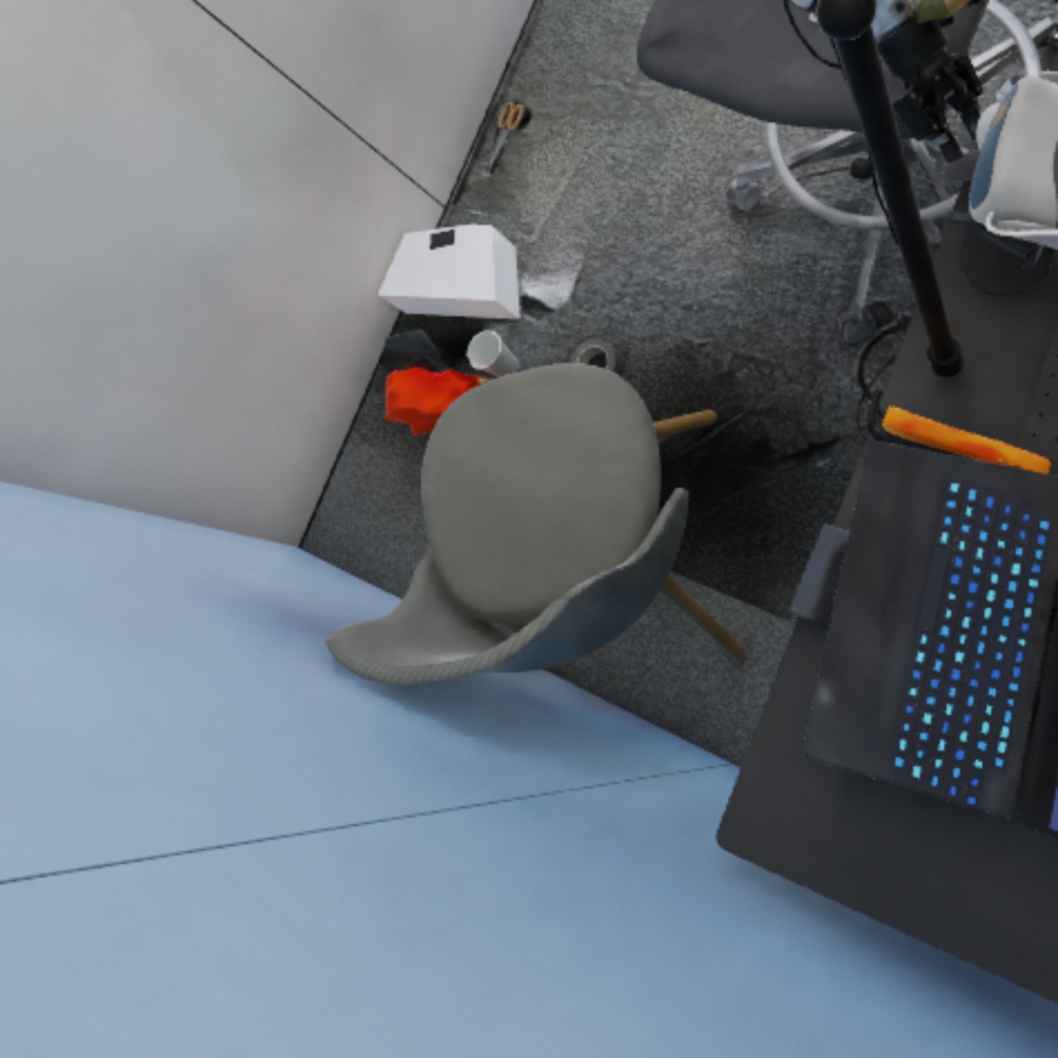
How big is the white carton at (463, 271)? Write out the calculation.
True size ≈ 31.9 cm
Edges: (387, 271), (516, 271)
Size in the image = 516 − 387 = 129 px
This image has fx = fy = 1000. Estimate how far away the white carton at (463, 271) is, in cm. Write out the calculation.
Depth = focal length × true size ÷ size in the image = 1000 × 31.9 ÷ 129 = 247.3 cm
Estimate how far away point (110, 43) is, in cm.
173.1
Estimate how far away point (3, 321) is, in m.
1.726
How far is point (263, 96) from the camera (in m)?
2.026
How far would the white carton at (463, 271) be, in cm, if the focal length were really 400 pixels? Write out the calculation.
Depth = focal length × true size ÷ size in the image = 400 × 31.9 ÷ 129 = 98.9 cm
